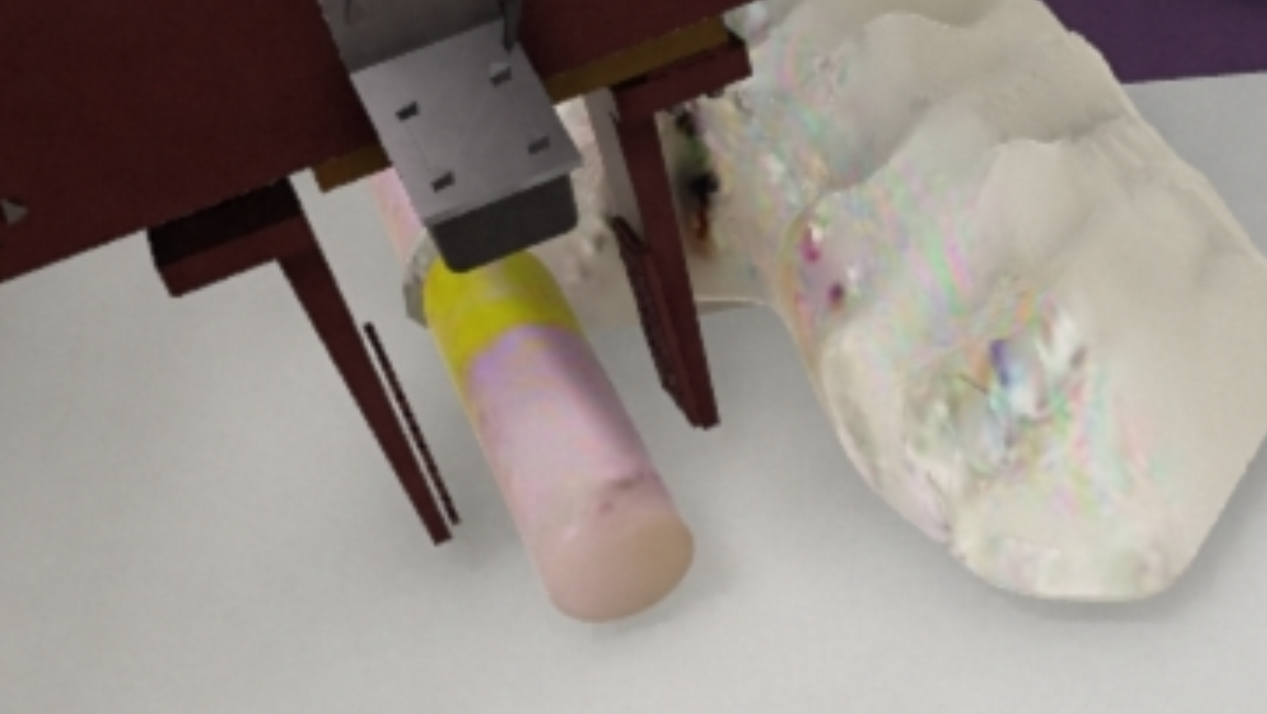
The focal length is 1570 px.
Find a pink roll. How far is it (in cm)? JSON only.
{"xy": [505, 341], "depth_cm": 33.5}
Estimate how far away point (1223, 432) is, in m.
0.316
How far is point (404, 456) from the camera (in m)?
0.313
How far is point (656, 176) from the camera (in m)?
0.301
